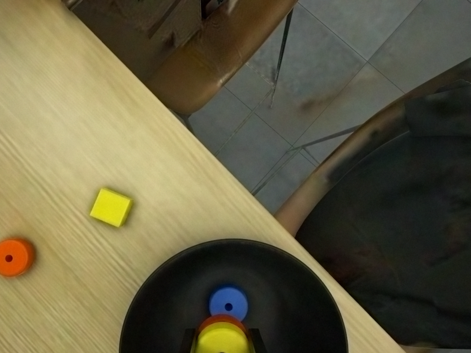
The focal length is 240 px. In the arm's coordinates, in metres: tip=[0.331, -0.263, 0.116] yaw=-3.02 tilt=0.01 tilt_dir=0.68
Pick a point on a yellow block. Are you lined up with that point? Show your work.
Yellow block: pixel (116, 215)
Spot straight below the gripper: (221, 304)
Offset right in the image: about -0.104 m
Offset up in the image: about 0.084 m
Image right, in the arm's axes = (cos(yaw), sin(yaw)) = (cos(-3.02), sin(-3.02)) = (-0.993, -0.121)
Image up, in the arm's axes = (-sin(yaw), cos(yaw)) = (0.121, -0.993)
Move = offset right * image right + offset up * image up = -0.104 * (-0.993, -0.121) + 0.084 * (0.121, -0.993) = (0.113, -0.071) m
Goal = tip + move = (0.331, -0.263) + (0.113, -0.071) = (0.444, -0.334) m
Length of the move = sqrt(0.113^2 + (-0.071)^2) = 0.133 m
Lined up (within 0.02 m)? 0.133 >= 0.02, so no
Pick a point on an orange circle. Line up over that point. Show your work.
Orange circle: pixel (13, 264)
Spot straight below the gripper: (221, 304)
Offset right in the image: about -0.204 m
Offset up in the image: about 0.035 m
Image right, in the arm's axes = (cos(yaw), sin(yaw)) = (cos(-3.02), sin(-3.02)) = (-0.993, -0.121)
Image up, in the arm's axes = (-sin(yaw), cos(yaw)) = (0.121, -0.993)
Move = offset right * image right + offset up * image up = -0.204 * (-0.993, -0.121) + 0.035 * (0.121, -0.993) = (0.207, -0.010) m
Goal = tip + move = (0.331, -0.263) + (0.207, -0.010) = (0.538, -0.273) m
Length of the move = sqrt(0.207^2 + (-0.010)^2) = 0.207 m
Already lined up (within 0.02 m)? 0.207 >= 0.02, so no
